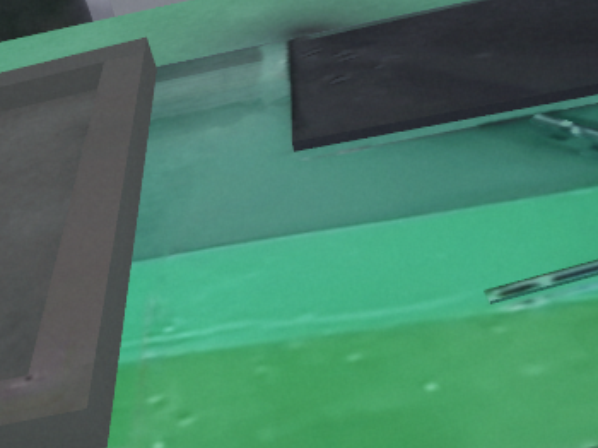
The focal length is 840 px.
* **closest to lens, pixel (554,81) or pixel (79,371):** pixel (79,371)
* **closest to lens, pixel (11,212) or pixel (72,341):** pixel (72,341)
* **closest to lens, pixel (84,373) or pixel (118,320):** pixel (84,373)
* **distance from camera to pixel (106,293):** 9 inches
* **Distance (pixel (554,81), pixel (106,293)):** 7 inches
* **straight-line distance pixel (118,320) to pixel (72,341):** 1 inch
